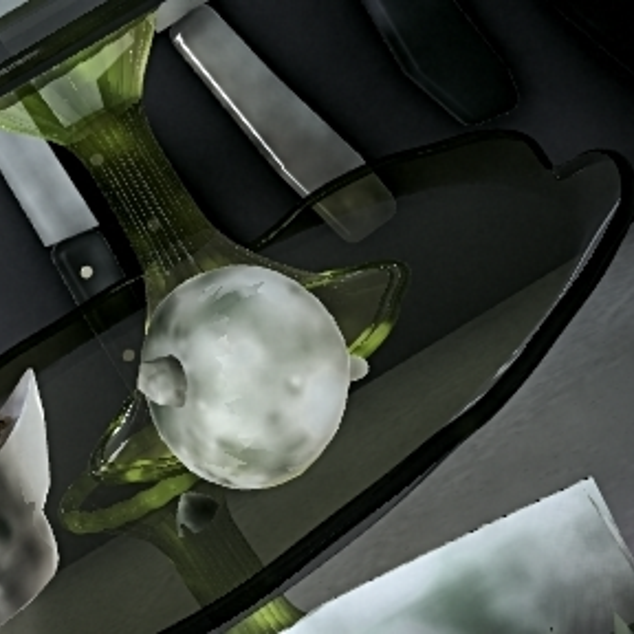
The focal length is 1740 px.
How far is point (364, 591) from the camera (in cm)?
29.7
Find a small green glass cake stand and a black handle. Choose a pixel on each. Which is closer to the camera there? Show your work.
Small green glass cake stand: at (5, 64), depth ≈ 37.7 cm
Black handle: at (463, 67), depth ≈ 74.5 cm
Comparison: 37.7 < 74.5
Closer to the camera: small green glass cake stand
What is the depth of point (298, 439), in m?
0.41
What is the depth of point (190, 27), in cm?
72.4
